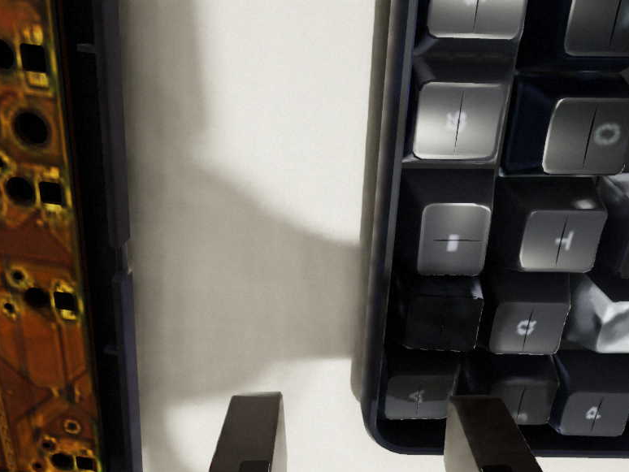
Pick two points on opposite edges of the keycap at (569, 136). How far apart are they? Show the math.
True size ≈ 1.8 cm
Opposite edges: (569, 176), (570, 71)
Apparent size = √((570 − 569)² + (176 − 71)²) = 105 px
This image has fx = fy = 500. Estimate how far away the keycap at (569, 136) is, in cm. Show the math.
Depth = focal length × true size ÷ apparent size = 500 × 1.8 ÷ 105 = 8.6 cm
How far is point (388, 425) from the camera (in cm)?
11.5
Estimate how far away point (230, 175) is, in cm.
9.4
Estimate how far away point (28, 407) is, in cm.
9.4
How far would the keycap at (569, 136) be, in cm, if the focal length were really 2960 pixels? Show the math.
Depth = focal length × true size ÷ apparent size = 2960 × 1.8 ÷ 105 = 50.7 cm
